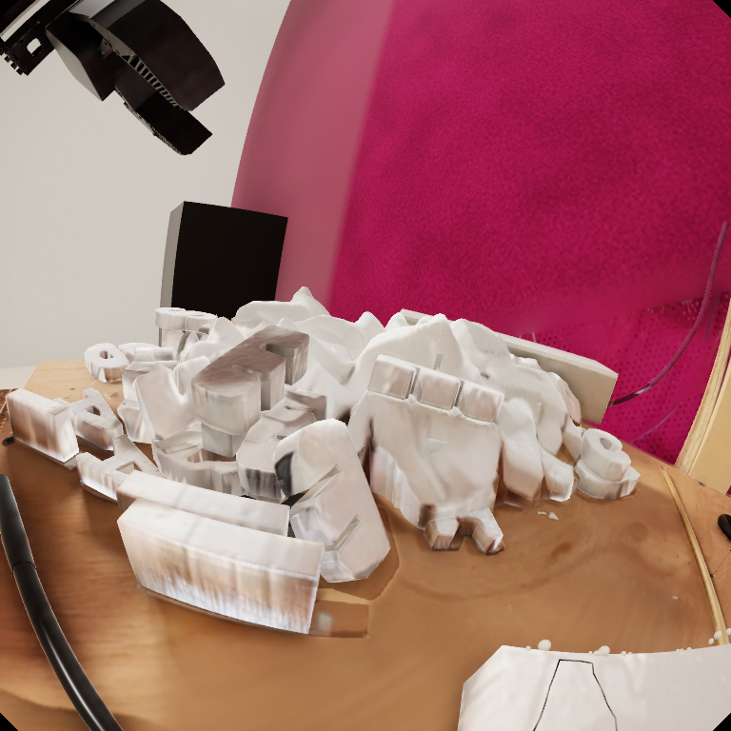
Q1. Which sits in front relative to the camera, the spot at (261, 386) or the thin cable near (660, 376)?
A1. It's the spot at (261, 386).

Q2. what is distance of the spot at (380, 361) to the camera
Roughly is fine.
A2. 15 centimetres, roughly.

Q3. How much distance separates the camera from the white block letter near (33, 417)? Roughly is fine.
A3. The camera is 12 centimetres from the white block letter near (33, 417).

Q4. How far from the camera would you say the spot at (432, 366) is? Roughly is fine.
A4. Depth: 20 centimetres.

